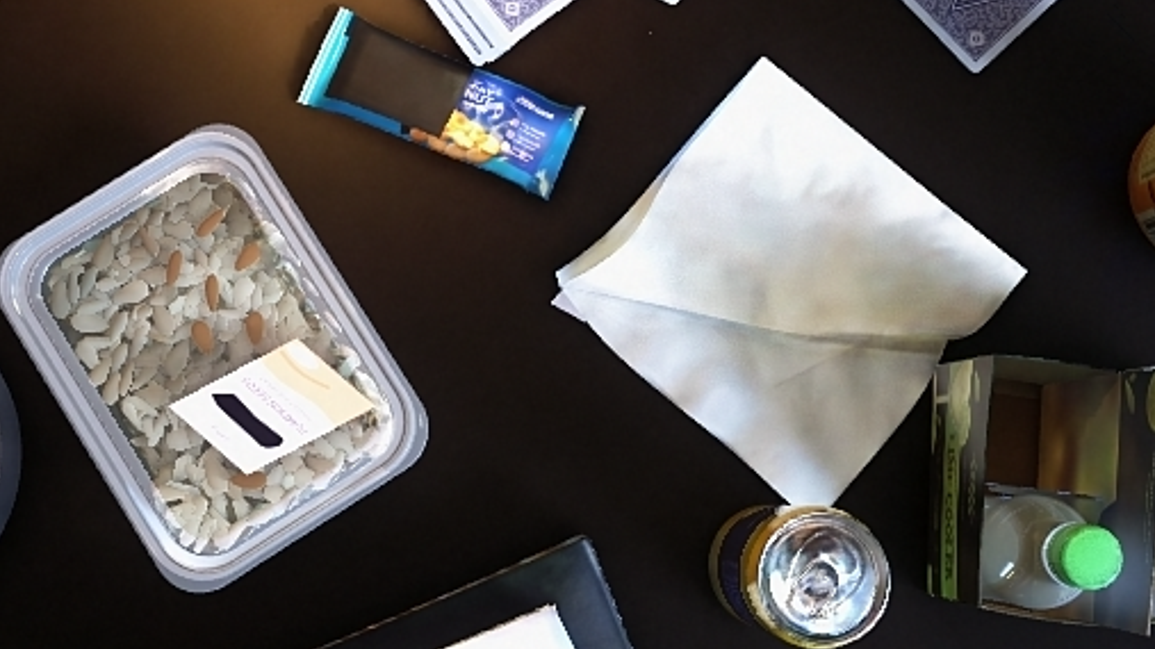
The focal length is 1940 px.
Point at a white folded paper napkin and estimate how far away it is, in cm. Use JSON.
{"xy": [762, 228], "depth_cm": 94.7}
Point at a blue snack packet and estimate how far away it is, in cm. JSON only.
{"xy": [404, 76], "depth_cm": 95.0}
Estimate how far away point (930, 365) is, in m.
0.942
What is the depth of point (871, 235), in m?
0.948
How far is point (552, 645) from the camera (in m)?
0.842
